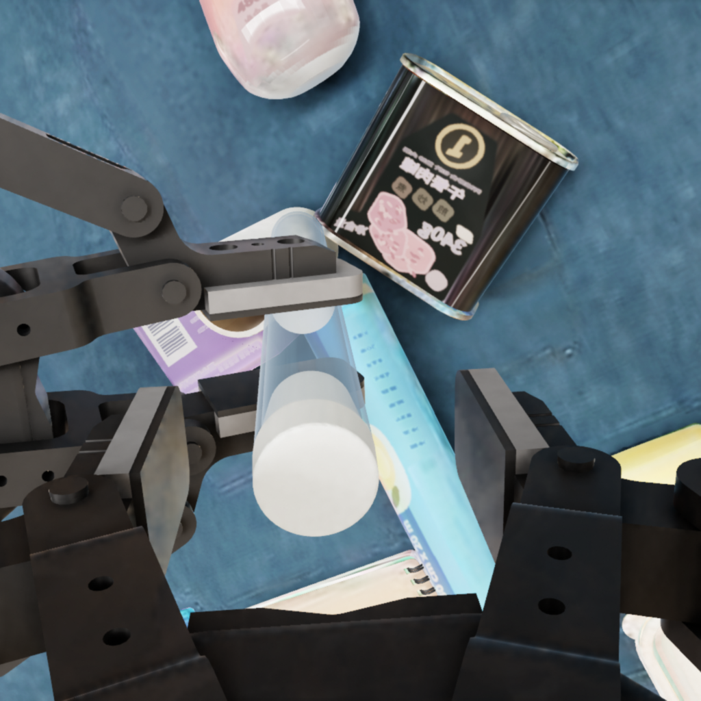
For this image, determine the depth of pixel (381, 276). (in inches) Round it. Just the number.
18
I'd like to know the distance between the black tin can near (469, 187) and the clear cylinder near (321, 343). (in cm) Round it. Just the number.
24
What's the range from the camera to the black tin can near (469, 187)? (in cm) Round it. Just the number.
38
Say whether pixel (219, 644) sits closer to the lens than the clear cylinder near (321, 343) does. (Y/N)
Y
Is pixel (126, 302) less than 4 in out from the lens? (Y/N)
N
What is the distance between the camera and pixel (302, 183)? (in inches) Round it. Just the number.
18
